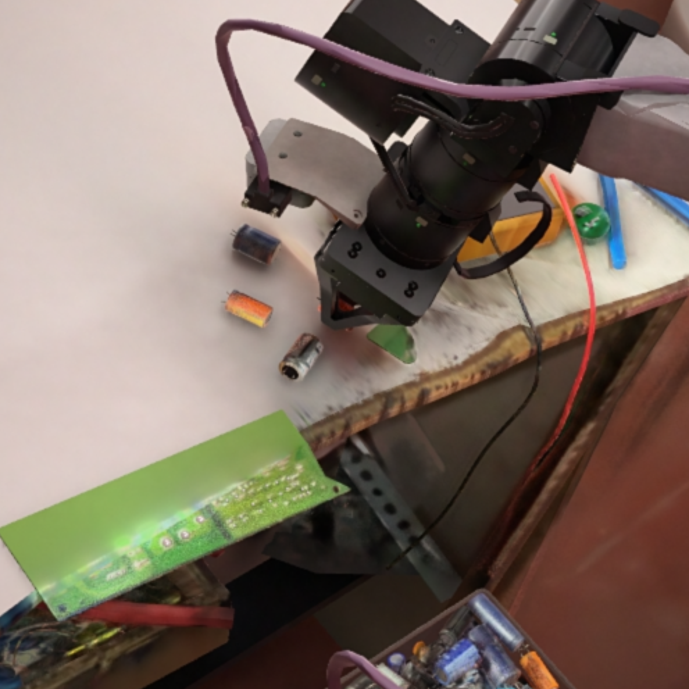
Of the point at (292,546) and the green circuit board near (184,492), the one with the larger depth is the point at (292,546).
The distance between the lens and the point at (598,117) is nine hundred forty-two millimetres.
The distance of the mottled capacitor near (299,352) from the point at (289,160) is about one hundred seventeen millimetres.
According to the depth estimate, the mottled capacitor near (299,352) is one thousand one hundred forty-two millimetres from the camera.
